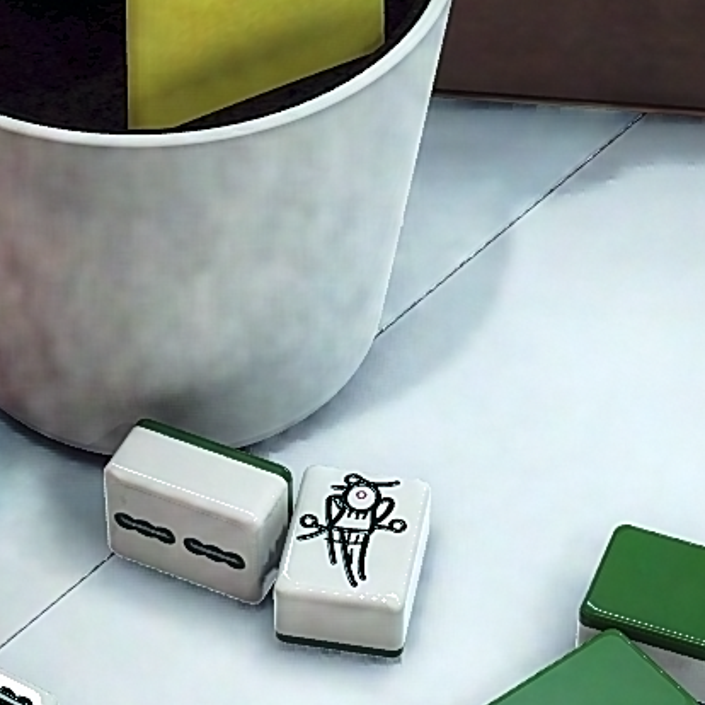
Measured in 3D, the distance from point [455, 312] to the bird mahjong tile @ [338, 535] is eleven centimetres.
The bird mahjong tile @ [338, 535] lies at roughly eighty-three centimetres from the camera.
Point [426, 516] lies at roughly eighty-four centimetres from the camera.
A straight line from point [193, 550] to point [649, 322] would be sixteen centimetres long.
